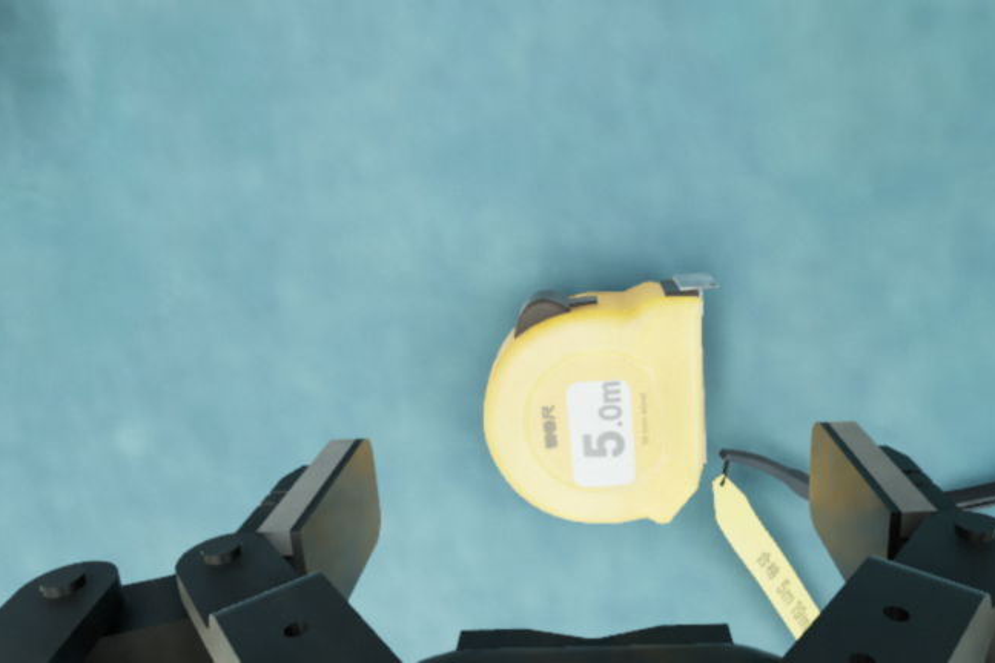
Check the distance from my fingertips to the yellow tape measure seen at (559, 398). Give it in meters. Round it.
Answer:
Approximately 0.05 m.
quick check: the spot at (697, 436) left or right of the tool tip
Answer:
Right.
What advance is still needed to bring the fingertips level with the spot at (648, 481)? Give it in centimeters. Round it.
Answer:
Approximately 5 cm.
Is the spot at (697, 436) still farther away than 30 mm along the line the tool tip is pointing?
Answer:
Yes.
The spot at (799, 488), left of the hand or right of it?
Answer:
Right.
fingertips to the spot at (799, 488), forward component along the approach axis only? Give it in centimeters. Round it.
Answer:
Approximately 7 cm.
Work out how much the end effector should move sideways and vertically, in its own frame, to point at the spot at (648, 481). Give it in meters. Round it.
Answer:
Right 0.02 m; down 0.03 m.
